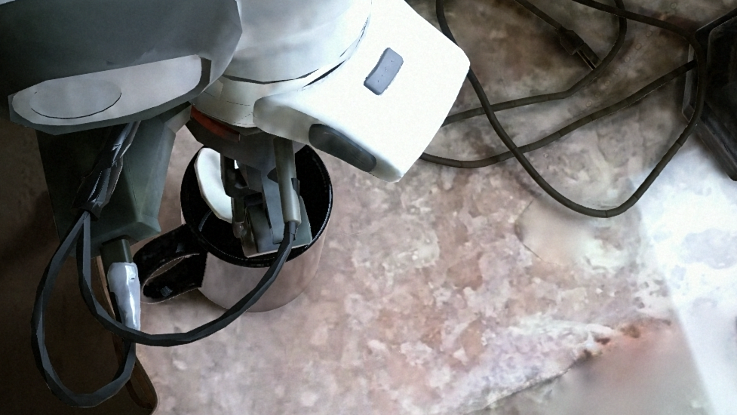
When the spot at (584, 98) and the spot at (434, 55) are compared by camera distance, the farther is the spot at (584, 98).
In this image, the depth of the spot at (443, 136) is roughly one thousand six millimetres.
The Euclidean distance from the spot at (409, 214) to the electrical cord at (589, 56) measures one hundred fifty-seven millimetres.
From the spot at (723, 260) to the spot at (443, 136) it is one hundred eighty-eight millimetres.
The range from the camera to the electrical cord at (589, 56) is one thousand twenty-five millimetres.
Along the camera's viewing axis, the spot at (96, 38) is five hundred forty-four millimetres out.
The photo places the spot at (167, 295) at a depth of nine hundred thirty-five millimetres.
